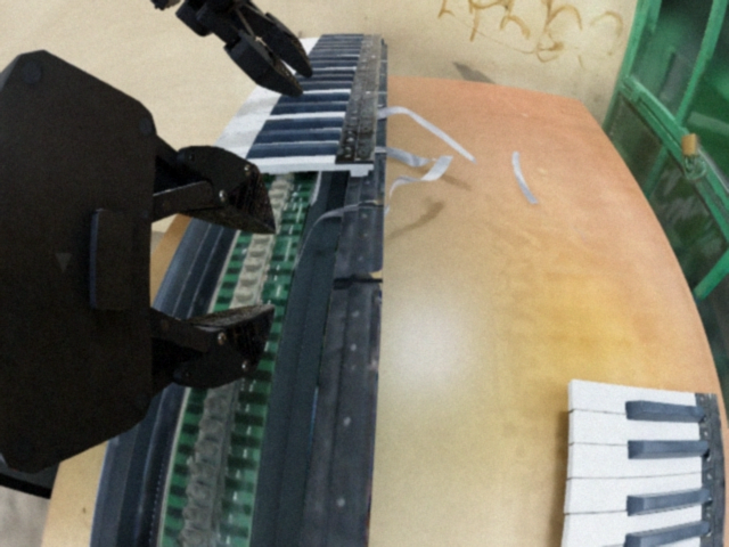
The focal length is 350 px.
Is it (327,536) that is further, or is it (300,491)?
(300,491)

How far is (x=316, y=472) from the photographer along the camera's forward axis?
0.164 m

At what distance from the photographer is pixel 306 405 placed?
0.229m

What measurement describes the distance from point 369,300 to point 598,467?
0.194 m

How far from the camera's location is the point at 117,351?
0.064 metres

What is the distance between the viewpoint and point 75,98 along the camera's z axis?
0.154 feet

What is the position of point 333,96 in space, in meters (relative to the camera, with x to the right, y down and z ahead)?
(-0.038, -0.215, 0.387)

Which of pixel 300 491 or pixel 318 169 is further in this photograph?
pixel 318 169

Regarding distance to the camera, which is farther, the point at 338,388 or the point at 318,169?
the point at 318,169

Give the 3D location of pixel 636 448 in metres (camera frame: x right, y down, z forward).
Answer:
(0.186, 0.120, 0.168)

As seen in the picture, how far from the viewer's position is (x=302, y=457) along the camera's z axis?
0.676ft

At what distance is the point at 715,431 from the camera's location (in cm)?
16.7

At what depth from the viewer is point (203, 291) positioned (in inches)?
11.20

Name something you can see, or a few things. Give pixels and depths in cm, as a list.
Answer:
- piano key block [255,132]: 35.2 cm
- brass padlock [691,144]: 31.2 cm
- green metal grille [658,119]: 40.1 cm

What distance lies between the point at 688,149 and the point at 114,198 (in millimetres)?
596

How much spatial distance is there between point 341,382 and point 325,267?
0.430 feet

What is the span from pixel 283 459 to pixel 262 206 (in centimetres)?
15.8

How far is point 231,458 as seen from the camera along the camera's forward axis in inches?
6.79
